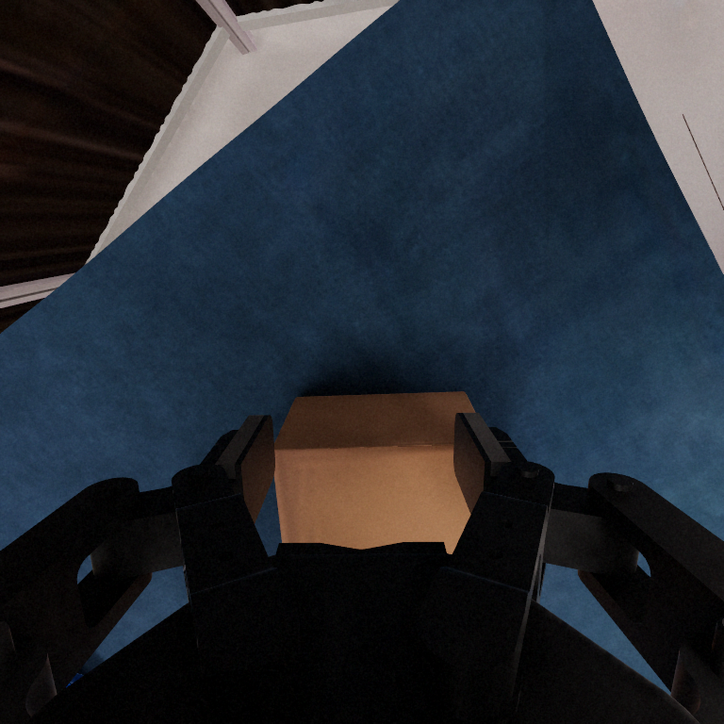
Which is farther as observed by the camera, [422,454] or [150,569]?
[422,454]

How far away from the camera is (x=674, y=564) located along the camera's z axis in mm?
79

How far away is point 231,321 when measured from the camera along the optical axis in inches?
9.11

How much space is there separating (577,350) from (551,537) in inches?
5.84

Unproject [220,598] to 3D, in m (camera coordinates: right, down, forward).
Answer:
(-0.019, 0.031, 0.061)

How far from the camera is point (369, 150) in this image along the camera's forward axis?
0.21m

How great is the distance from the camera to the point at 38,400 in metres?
0.25

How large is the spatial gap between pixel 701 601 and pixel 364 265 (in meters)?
0.18

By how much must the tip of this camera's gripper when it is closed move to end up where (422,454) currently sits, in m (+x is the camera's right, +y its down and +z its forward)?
(0.023, 0.010, 0.031)

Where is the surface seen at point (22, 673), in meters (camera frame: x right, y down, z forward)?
(-0.050, 0.046, 0.068)

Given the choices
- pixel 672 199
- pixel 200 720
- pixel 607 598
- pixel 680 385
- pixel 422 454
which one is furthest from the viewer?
pixel 680 385

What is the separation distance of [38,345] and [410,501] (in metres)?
0.20

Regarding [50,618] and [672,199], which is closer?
[50,618]

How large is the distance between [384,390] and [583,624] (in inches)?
7.58

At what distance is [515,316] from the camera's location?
0.23 meters

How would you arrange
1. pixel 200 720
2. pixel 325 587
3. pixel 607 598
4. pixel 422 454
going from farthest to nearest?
pixel 422 454
pixel 607 598
pixel 325 587
pixel 200 720

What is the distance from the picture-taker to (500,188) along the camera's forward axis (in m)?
0.21

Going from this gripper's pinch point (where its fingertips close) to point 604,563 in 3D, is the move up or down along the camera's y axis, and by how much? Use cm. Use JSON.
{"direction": "down", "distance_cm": 1.7}

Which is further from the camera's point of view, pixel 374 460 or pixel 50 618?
pixel 374 460

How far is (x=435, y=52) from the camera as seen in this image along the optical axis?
0.19 metres

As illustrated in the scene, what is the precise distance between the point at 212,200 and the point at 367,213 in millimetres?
72

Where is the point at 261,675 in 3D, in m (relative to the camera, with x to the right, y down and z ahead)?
(-0.011, 0.035, 0.052)

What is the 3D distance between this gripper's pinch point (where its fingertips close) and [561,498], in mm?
65

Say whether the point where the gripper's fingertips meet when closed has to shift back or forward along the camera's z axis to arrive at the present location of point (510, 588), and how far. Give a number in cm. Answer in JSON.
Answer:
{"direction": "back", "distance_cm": 9.0}

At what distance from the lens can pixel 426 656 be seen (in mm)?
54

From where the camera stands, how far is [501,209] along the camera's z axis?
0.21m

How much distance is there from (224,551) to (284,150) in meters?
0.18
